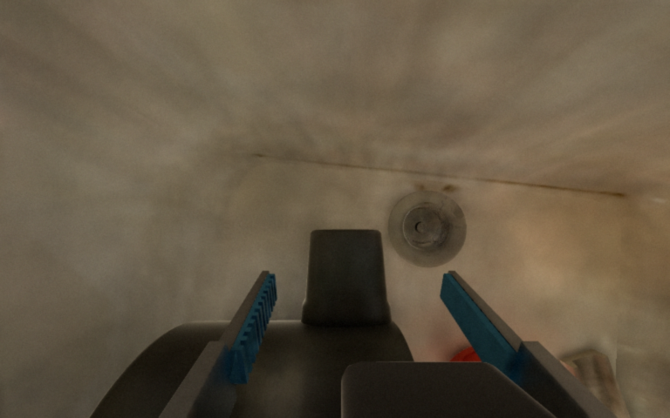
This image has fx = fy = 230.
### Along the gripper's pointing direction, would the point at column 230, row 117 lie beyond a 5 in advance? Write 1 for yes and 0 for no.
0

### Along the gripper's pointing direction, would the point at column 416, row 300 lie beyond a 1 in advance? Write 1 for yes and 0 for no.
1

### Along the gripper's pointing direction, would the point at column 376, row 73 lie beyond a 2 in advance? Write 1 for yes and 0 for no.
0

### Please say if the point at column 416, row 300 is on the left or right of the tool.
right

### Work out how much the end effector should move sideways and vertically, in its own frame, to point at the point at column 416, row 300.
2.4 in to the right / 2.6 in down

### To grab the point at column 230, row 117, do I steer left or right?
left

